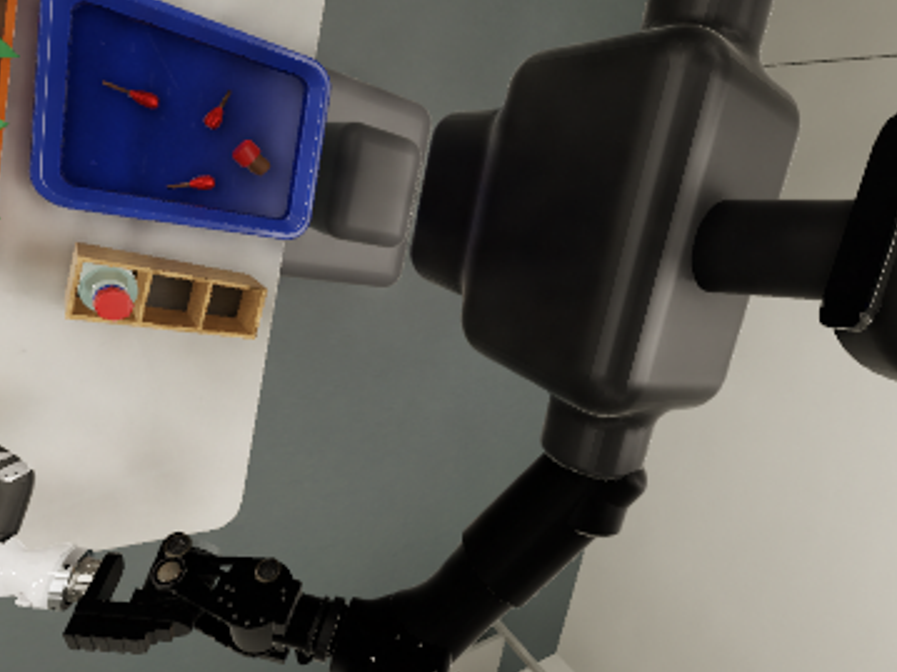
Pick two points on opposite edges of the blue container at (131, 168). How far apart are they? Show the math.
Real size ≈ 22.4 cm
Edge pixels: (159, 221), (189, 13)
Size in the image = √((189 − 159)² + (221 − 13)²) = 210 px
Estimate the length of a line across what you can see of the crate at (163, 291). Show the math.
Real size ≈ 8.1 cm
Edge pixels: (159, 329), (172, 260)
Size in the image = √((172 − 159)² + (329 − 260)²) = 70 px
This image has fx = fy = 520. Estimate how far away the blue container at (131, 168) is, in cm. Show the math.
Depth = focal length × real size ÷ size in the image = 520 × 22.4 ÷ 210 = 55.5 cm
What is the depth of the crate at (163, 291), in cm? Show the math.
Depth = focal length × real size ÷ size in the image = 520 × 8.1 ÷ 70 = 60.2 cm
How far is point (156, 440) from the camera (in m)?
0.675
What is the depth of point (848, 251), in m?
0.276
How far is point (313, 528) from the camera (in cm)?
171.7
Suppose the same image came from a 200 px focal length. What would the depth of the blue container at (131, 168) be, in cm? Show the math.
Depth = focal length × real size ÷ size in the image = 200 × 22.4 ÷ 210 = 21.3 cm
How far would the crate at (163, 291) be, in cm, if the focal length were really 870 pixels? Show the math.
Depth = focal length × real size ÷ size in the image = 870 × 8.1 ÷ 70 = 100.7 cm
